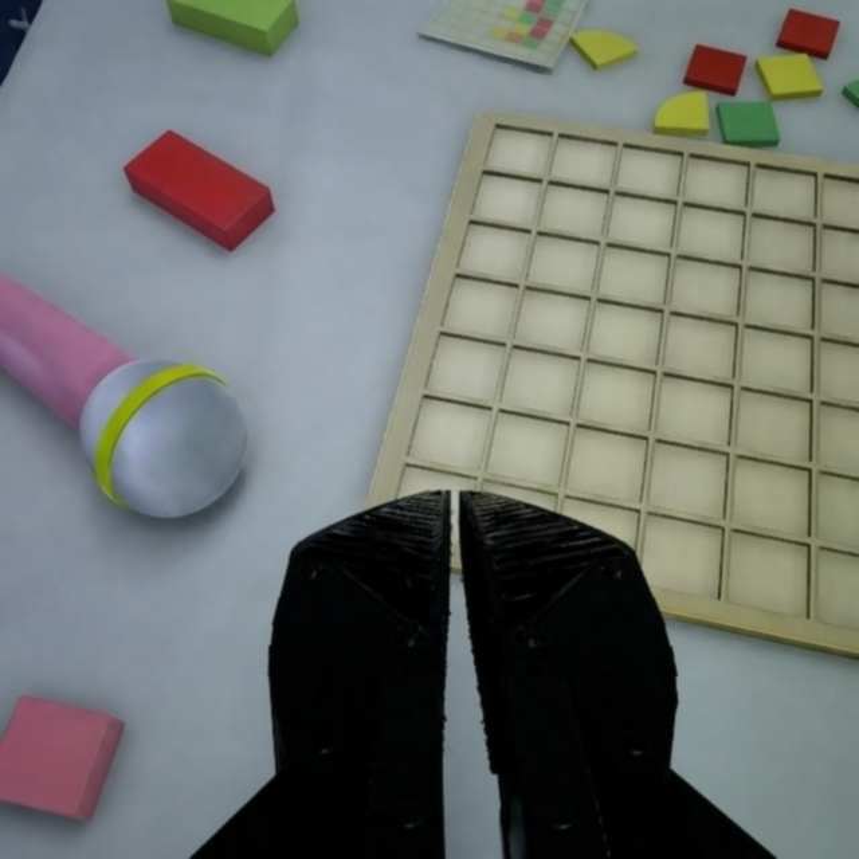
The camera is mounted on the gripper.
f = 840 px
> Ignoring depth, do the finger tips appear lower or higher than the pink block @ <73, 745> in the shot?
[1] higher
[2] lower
1
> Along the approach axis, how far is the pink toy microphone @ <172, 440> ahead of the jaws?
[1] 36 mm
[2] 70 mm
2
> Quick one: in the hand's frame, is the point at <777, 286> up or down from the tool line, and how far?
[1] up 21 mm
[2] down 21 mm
1
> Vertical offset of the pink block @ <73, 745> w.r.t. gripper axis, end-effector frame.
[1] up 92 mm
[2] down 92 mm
2
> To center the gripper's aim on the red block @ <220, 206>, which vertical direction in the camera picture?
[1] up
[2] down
1
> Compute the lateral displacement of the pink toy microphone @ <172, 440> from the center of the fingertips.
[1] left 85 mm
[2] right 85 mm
1
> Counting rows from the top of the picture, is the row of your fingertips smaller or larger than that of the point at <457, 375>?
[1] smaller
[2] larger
2
